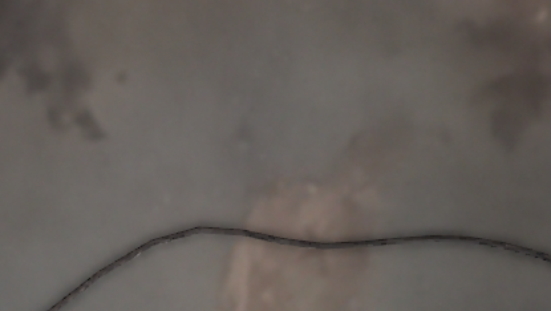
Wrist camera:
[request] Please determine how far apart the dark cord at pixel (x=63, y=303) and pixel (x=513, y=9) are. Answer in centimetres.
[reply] It comes to 51.5 centimeters.
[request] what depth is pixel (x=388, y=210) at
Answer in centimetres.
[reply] About 76.0 centimeters from the camera.
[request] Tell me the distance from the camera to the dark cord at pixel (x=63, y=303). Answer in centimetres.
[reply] It's 73.1 centimeters away.
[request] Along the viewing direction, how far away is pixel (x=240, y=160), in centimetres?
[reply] It's 76.4 centimeters away.
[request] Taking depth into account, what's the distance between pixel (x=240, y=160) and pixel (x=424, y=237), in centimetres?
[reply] Roughly 18.7 centimeters.
